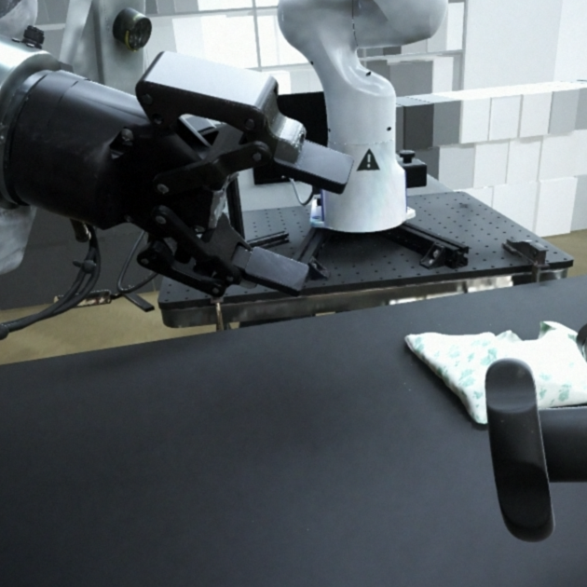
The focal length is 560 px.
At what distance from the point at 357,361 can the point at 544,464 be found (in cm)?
49.0

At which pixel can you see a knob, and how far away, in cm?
(542, 451), 20.3 cm

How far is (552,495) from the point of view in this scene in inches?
18.77

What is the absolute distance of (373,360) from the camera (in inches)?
27.22

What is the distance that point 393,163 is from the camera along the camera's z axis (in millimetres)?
921

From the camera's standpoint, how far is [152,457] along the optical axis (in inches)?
21.88

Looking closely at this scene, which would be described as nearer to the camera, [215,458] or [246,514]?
[246,514]

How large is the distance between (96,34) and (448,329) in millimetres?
568

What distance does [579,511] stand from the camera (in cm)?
45.9

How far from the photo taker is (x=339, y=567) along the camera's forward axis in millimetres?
427

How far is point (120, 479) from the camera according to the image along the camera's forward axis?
1.743 feet

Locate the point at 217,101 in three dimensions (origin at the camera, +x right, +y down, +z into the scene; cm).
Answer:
(-3.3, -8.4, 24.4)

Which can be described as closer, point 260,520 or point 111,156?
point 111,156

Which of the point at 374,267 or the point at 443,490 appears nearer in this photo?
the point at 443,490

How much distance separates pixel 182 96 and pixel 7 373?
1.989ft

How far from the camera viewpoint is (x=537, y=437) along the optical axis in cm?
20.3

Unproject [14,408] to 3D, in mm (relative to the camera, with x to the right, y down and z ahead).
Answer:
(-324, 134, 651)

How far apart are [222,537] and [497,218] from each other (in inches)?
34.09
